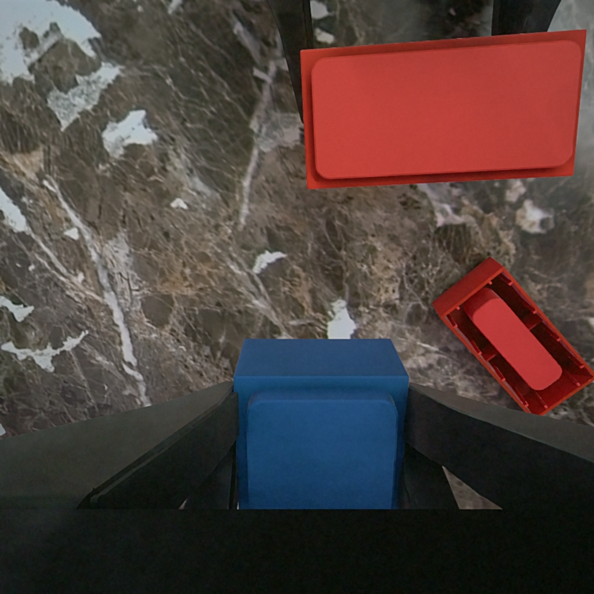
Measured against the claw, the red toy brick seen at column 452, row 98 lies right.
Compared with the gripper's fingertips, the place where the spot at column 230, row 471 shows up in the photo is lower.
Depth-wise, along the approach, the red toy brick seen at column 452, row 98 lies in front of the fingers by 3 centimetres.
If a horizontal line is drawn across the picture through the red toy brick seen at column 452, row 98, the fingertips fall below it.
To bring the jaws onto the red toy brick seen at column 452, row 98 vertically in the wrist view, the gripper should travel 6 centimetres up.
